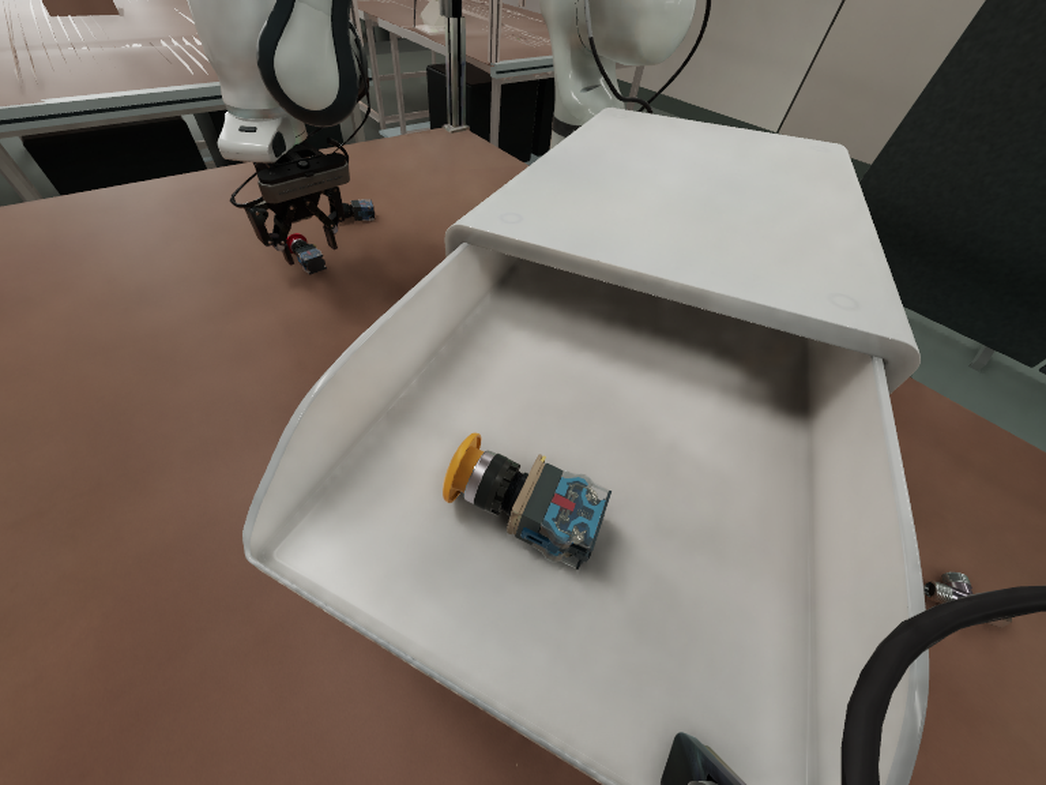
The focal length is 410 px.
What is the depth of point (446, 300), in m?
0.285
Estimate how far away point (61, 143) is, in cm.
138.8
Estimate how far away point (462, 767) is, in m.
0.318
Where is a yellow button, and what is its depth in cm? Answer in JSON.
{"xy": [564, 530], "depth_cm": 18.6}
